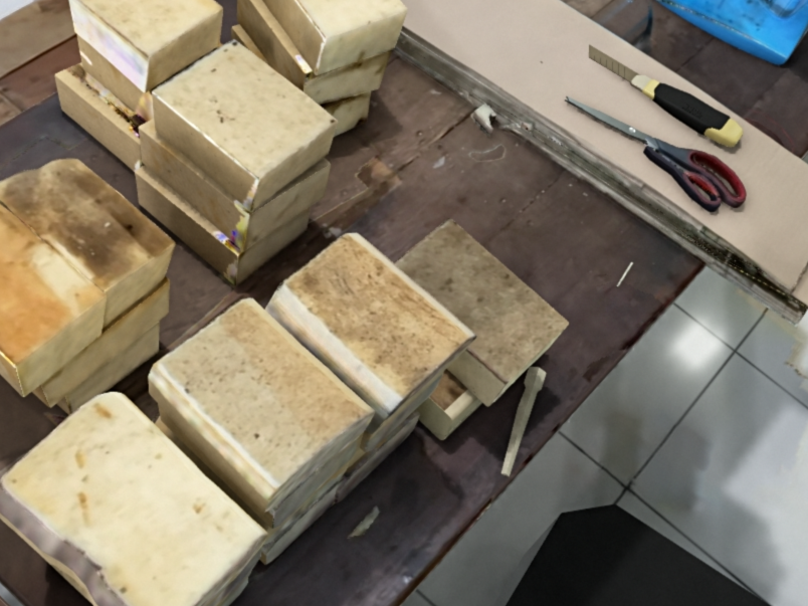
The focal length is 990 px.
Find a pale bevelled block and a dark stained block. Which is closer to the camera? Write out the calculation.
Pale bevelled block: at (98, 466), depth ≈ 63.3 cm
Dark stained block: at (98, 241), depth ≈ 76.3 cm
Depths: 63.3 < 76.3
Closer to the camera: pale bevelled block
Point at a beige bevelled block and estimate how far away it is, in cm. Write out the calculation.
Location: (227, 381)
Opposite edges: (192, 334), (322, 465)
Span in the image = √((322 - 192)² + (465 - 334)²) = 185 px
Physical span ≈ 12.8 cm
Distance = focal length × physical span / span in the image = 990 × 12.8 / 185 = 68.5 cm
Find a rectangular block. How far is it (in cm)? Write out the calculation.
Location: (154, 310)
Opposite edges: (39, 398), (168, 293)
Span in the image = √((168 - 39)² + (398 - 293)²) = 166 px
Physical span ≈ 13.4 cm
Distance = focal length × physical span / span in the image = 990 × 13.4 / 166 = 79.9 cm
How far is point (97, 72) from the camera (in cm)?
94.2
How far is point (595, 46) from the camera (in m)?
1.119
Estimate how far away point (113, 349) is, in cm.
81.7
